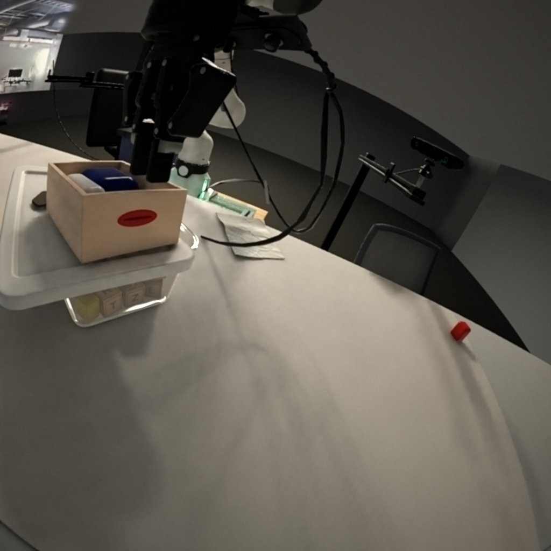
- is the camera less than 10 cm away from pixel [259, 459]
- Nope
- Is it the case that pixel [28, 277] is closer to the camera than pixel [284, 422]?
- Yep
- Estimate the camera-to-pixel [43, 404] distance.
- 18.3 cm
